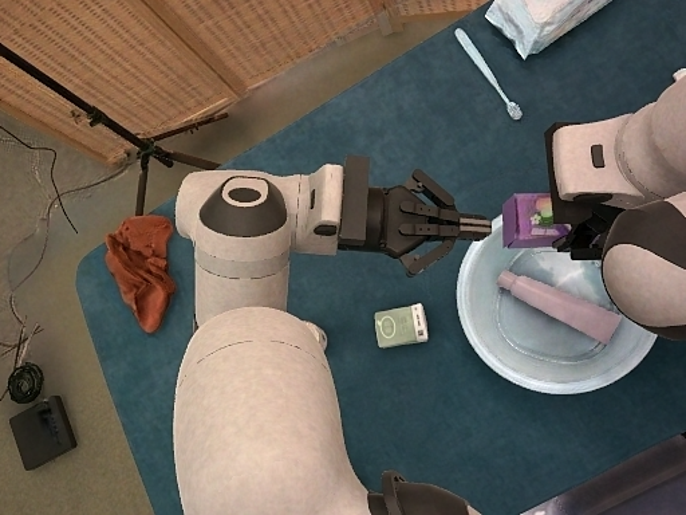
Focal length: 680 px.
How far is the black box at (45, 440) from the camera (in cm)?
210.1
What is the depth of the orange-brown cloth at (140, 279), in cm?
119.9
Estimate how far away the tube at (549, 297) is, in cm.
90.5
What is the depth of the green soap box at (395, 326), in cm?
100.6
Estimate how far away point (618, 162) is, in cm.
58.5
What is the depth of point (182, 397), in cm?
43.2
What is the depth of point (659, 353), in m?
0.919
